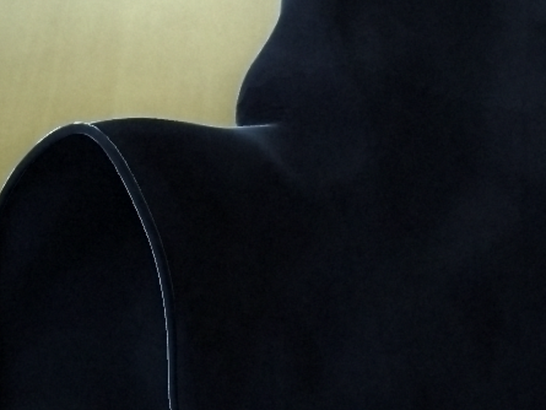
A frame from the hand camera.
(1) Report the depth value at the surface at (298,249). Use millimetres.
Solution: Approximately 190 millimeters.
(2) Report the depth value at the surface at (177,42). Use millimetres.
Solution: Approximately 281 millimeters.
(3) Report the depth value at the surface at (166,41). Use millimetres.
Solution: Approximately 281 millimeters.
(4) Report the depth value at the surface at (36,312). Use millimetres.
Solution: Approximately 213 millimeters.
